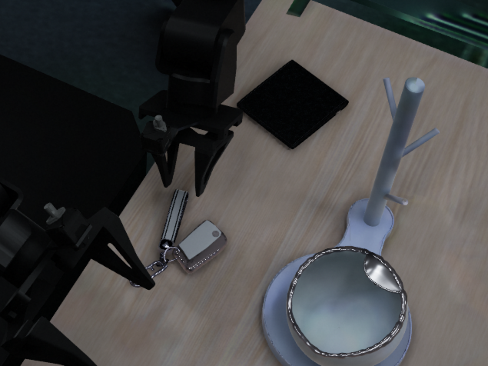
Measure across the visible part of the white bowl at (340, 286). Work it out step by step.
True size ≈ 12.8 cm
Edges: (286, 308), (407, 308)
Apparent size = 407 − 286 = 121 px
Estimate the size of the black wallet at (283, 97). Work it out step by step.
True size ≈ 9.9 cm
Edges: (263, 81), (321, 126)
Apparent size = √((321 − 263)² + (126 − 81)²) = 73 px
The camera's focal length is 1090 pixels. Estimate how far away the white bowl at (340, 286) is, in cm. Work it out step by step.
Distance = focal length × true size / apparent size = 1090 × 12.8 / 121 = 115.3 cm
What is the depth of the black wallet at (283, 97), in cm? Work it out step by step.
Distance = focal length × true size / apparent size = 1090 × 9.9 / 73 = 147.8 cm
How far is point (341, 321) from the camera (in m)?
1.222
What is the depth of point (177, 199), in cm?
130.9
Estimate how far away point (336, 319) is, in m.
1.223
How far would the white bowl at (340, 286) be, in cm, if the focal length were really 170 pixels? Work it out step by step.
Distance = focal length × true size / apparent size = 170 × 12.8 / 121 = 18.0 cm
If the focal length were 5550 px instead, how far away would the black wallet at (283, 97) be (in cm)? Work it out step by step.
Distance = focal length × true size / apparent size = 5550 × 9.9 / 73 = 752.7 cm
